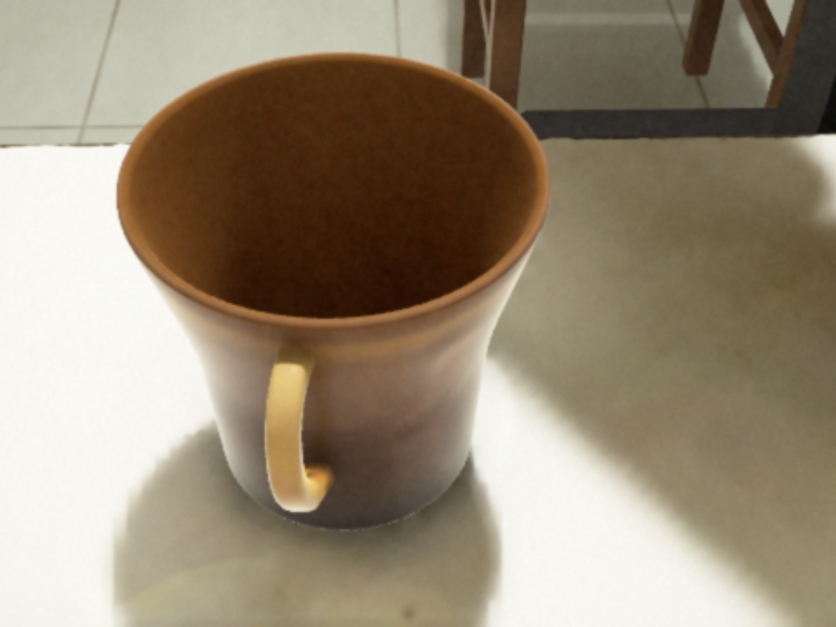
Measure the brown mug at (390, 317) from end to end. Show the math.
Real size ~ 10.8 cm
Edge pixels: (272, 59), (460, 470)
Size in pixels = sqrt((460 - 272)**2 + (470 - 59)**2) = 452 px
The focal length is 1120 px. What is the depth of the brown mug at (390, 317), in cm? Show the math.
Distance from the camera = focal length * real size / size in pixels = 1120 * 10.8 / 452 = 26.8 cm
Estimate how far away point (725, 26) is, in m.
1.83
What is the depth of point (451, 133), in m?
0.27
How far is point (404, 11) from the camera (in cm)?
184.0
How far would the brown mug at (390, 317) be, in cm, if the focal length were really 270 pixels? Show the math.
Distance from the camera = focal length * real size / size in pixels = 270 * 10.8 / 452 = 6.5 cm
